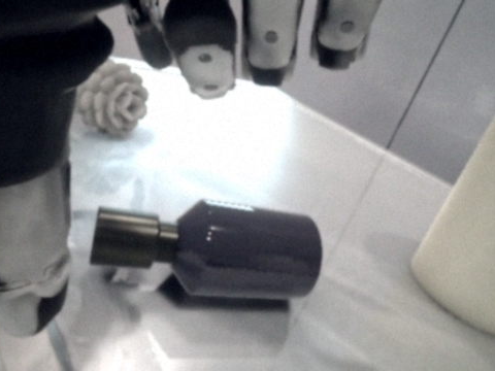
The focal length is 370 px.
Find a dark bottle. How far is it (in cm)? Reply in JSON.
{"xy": [277, 255], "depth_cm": 15.7}
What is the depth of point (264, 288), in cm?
15.9
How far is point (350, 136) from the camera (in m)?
0.576
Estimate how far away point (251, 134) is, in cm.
41.3
